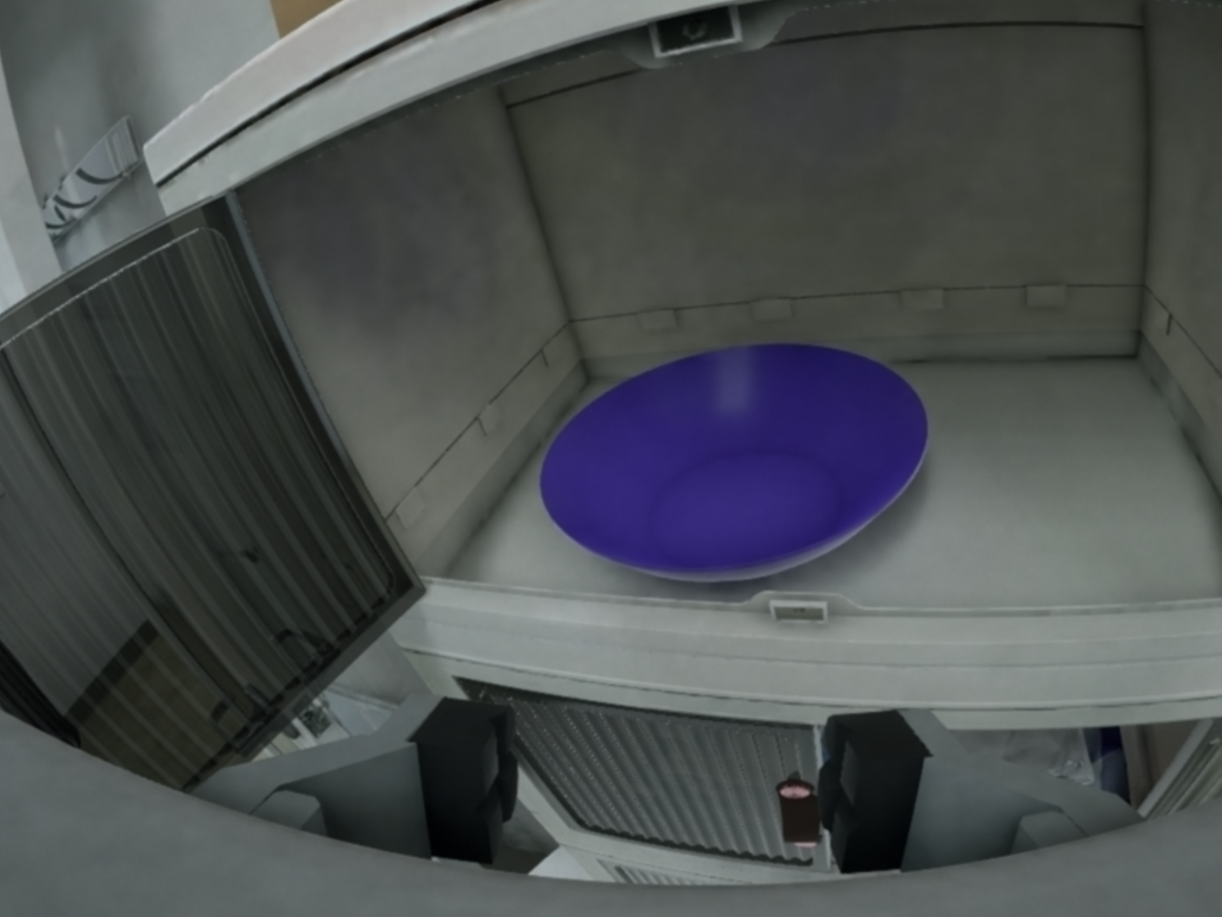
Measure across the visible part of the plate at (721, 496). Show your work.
Real size ~ 19.5 cm
Opposite edges: (544, 502), (927, 425)
Apparent size = sqrt((927 - 544)**2 + (502 - 425)**2) = 391 px
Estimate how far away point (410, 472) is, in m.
0.346
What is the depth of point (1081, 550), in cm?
27.1
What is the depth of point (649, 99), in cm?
39.9
